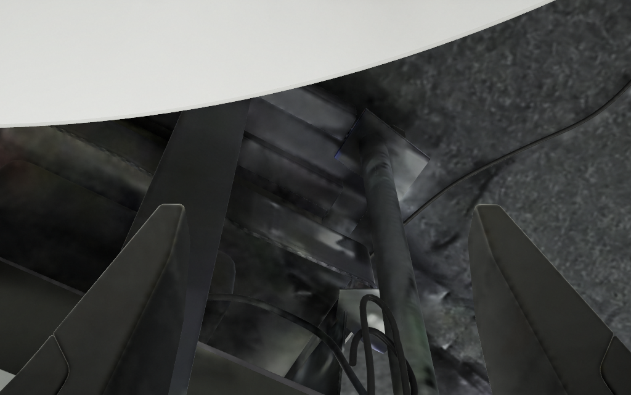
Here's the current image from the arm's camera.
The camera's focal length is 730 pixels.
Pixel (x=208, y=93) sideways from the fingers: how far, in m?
Left by 0.048 m.

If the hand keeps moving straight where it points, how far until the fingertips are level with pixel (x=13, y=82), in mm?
162 mm.

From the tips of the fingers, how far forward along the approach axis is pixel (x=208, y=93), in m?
0.160 m.

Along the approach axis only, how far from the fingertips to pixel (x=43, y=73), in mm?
162 mm.

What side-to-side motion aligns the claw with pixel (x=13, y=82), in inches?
Left by 5.1 in.

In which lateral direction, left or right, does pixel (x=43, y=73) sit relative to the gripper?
Left.

